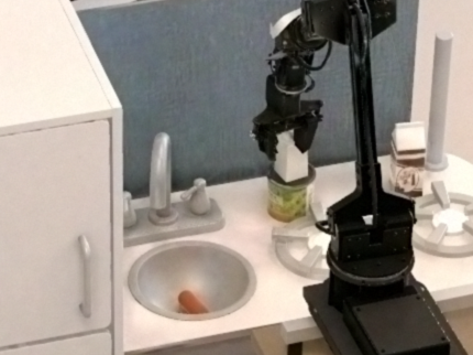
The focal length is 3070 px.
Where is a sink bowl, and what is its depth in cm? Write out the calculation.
Location: (157, 293)
Edges: (127, 280), (257, 280)
Size in the image = 257 - 127 = 130 px
Physical size ≈ 16.4 cm
Distance from the camera = focal length * physical size / size in the image = 3070 * 16.4 / 130 = 387.3 cm
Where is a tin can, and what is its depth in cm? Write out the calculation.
Location: (286, 197)
Edges: (267, 192), (313, 192)
Size in the image = 313 - 267 = 46 px
Physical size ≈ 6.0 cm
Distance from the camera = focal length * physical size / size in the image = 3070 * 6.0 / 46 = 400.4 cm
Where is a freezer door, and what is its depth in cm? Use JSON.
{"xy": [44, 205], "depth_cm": 358.1}
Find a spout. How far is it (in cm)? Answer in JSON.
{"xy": [156, 202], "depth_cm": 383.5}
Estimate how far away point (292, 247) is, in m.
3.94
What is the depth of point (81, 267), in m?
3.65
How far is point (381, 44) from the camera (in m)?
4.00
